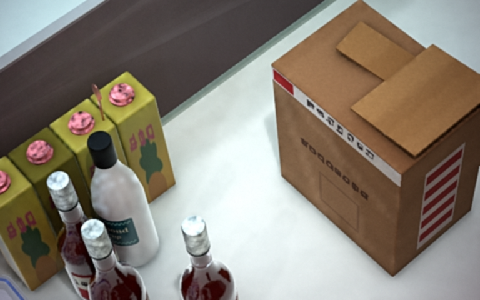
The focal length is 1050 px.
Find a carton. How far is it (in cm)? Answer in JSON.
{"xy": [346, 115], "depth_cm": 140.6}
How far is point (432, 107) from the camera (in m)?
1.386
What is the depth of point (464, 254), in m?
1.601
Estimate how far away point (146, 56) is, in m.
1.625
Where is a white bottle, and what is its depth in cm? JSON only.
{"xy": [130, 200], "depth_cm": 149.2}
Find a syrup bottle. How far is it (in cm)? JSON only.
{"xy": [200, 284], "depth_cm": 141.8}
